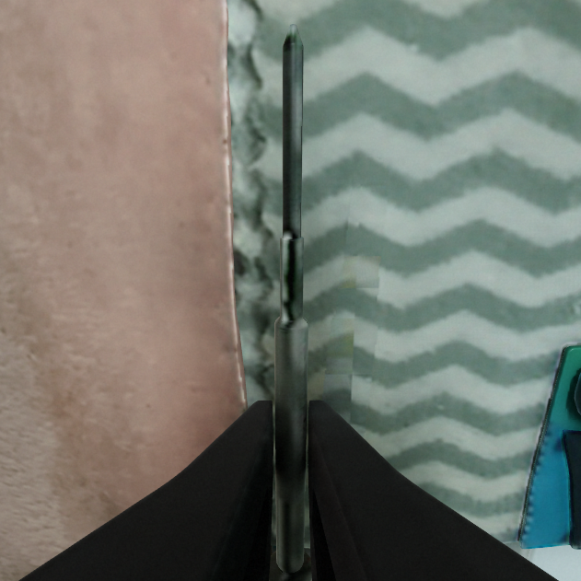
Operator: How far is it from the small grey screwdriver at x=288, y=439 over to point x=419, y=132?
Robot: About 7.7 cm.
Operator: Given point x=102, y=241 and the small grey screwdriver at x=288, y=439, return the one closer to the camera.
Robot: The small grey screwdriver at x=288, y=439 sits closer.
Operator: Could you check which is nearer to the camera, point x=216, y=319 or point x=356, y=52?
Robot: Point x=356, y=52 is closer to the camera.
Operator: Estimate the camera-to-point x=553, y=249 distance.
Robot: Close to 11.0 cm.
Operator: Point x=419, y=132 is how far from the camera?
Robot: That's 10.0 cm.
